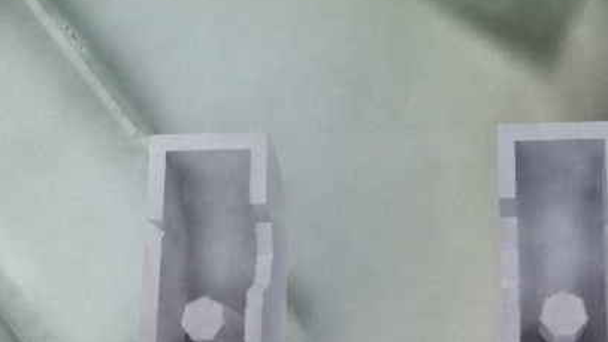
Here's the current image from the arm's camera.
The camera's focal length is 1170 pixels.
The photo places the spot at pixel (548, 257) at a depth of 104 millimetres.
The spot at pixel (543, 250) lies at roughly 104 millimetres from the camera.
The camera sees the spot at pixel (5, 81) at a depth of 186 millimetres.
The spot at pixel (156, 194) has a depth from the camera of 103 millimetres.
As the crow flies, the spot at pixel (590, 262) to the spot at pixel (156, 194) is 39 millimetres.
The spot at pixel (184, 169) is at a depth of 107 millimetres.
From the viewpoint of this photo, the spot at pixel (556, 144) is 99 millimetres away.
